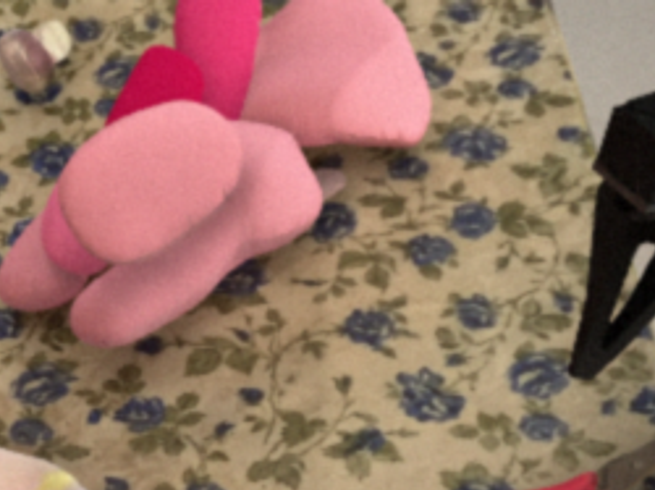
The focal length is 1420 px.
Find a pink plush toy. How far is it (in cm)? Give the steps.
Pixel: (218, 121)
Edge pixels: (131, 71), (271, 251)
Apparent size = √((271 - 131)² + (251 - 71)²) = 228 px
Actual size ≈ 10.7 cm
Distance from the camera = focal length × actual size / apparent size = 1420 × 10.7 / 228 = 66.6 cm
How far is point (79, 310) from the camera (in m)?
0.605
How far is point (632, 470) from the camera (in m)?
0.556
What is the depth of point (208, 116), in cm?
61.3
